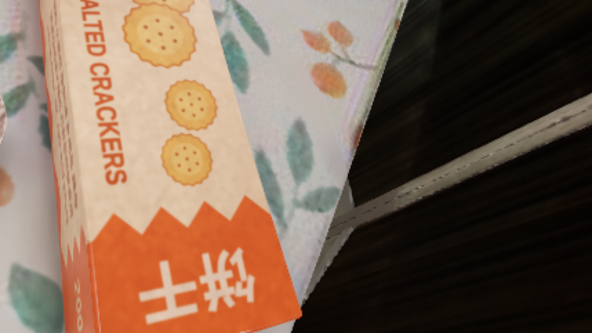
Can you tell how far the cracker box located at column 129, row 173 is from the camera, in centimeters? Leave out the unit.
21.0
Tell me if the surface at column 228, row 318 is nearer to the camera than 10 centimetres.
no
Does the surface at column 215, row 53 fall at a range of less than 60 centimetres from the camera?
yes
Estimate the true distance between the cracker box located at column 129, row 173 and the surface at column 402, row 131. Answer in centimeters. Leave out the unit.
96.0
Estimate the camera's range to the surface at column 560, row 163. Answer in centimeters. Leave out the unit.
81.1
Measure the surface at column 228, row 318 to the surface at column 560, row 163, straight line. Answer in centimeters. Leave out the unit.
70.5
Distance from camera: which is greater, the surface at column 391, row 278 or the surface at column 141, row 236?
surface at column 391, row 278
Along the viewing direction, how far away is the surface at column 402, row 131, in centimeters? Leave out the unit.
113.0
